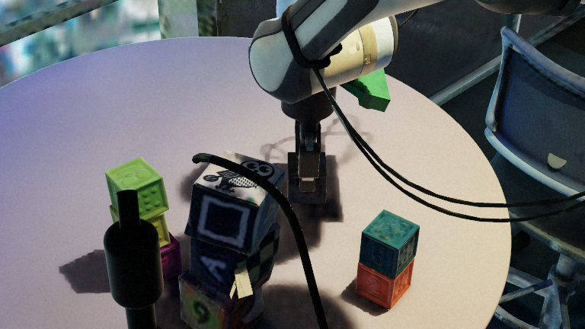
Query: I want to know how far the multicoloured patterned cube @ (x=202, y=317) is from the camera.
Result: roughly 112.5 centimeters
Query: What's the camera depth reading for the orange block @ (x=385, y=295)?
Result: roughly 118.3 centimeters
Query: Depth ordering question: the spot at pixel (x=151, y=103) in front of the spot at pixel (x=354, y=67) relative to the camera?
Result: no
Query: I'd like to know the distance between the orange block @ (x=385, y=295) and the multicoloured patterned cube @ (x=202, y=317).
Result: roughly 23.8 centimeters
